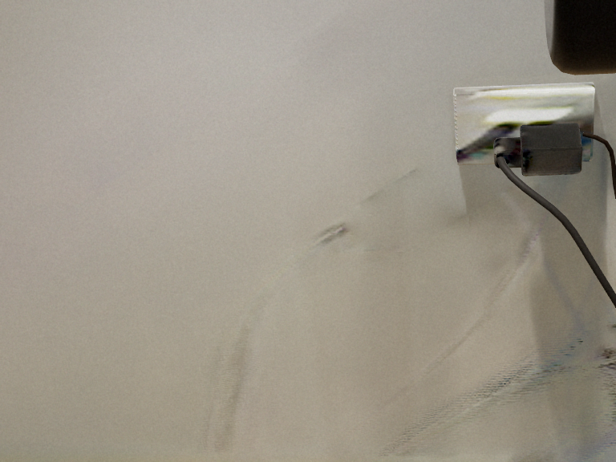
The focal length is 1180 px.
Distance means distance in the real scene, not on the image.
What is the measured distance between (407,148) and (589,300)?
270 millimetres

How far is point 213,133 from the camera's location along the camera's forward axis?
117.6cm

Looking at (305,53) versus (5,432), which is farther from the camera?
(5,432)

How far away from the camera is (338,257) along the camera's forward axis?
4.122 feet

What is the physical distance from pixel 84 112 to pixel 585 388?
63.1cm

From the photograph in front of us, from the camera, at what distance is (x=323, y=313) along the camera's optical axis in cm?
130.7

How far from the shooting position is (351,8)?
1.074m

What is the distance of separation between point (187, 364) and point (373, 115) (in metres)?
0.414

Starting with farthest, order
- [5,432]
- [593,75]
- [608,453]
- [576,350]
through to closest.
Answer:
[5,432], [608,453], [576,350], [593,75]

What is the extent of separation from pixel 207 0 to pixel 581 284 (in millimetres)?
491

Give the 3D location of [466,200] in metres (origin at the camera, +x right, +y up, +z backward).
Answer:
(0.160, 0.030, -1.191)

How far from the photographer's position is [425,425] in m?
1.398

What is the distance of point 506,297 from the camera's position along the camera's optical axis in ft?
4.145

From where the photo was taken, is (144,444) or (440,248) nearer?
(440,248)

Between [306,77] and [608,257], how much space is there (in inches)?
14.46

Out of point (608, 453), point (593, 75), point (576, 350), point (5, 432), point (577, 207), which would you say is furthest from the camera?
point (5, 432)

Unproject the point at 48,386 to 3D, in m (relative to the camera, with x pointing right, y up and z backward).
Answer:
(-0.315, -0.188, -1.432)

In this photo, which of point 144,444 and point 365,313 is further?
point 144,444

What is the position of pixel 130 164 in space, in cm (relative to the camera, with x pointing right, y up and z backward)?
(-18.3, 6.8, -121.2)

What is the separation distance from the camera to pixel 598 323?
1.271 metres

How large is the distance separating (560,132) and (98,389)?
25.71 inches

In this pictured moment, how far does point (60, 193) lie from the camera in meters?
1.246

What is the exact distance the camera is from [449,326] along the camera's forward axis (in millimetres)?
1298
